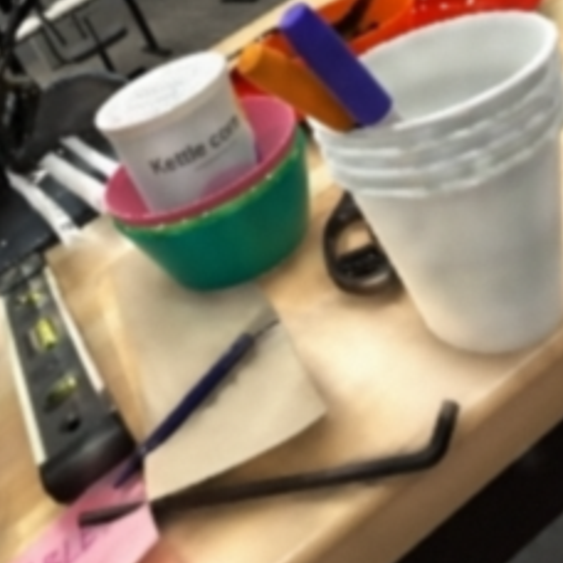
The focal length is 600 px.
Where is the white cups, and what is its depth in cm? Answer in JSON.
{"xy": [482, 253], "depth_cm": 19.7}
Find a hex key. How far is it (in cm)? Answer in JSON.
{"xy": [260, 490], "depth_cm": 22.0}
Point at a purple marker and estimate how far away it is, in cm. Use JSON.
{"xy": [329, 62], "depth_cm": 16.2}
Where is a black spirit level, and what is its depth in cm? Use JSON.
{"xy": [60, 421], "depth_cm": 28.7}
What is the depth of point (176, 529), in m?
0.228
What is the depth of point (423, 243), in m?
0.203
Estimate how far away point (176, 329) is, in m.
0.326
